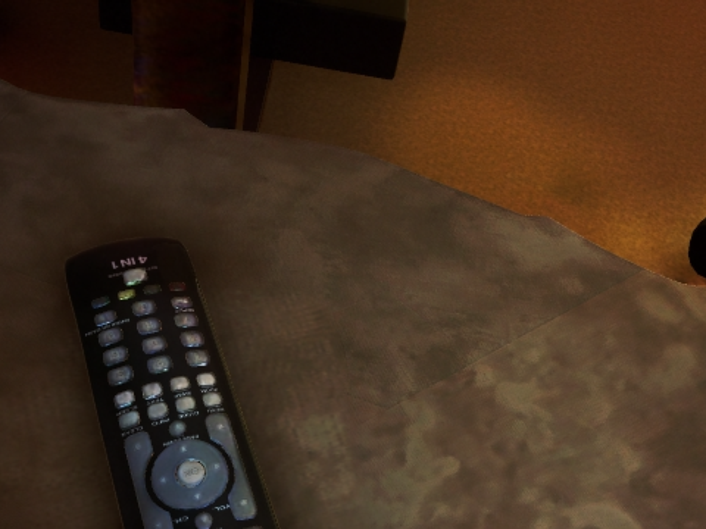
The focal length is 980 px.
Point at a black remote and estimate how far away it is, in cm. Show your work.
Pixel: (159, 362)
Edge pixels: (95, 409), (229, 376)
Size in pixels = sqrt((229 - 95)**2 + (409 - 376)**2) = 138 px
True size ~ 4.8 cm
Depth = focal length * true size / size in pixels = 980 * 4.8 / 138 = 34.1 cm
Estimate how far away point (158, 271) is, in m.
0.379
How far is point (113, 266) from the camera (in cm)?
37.7
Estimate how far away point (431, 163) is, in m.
1.308
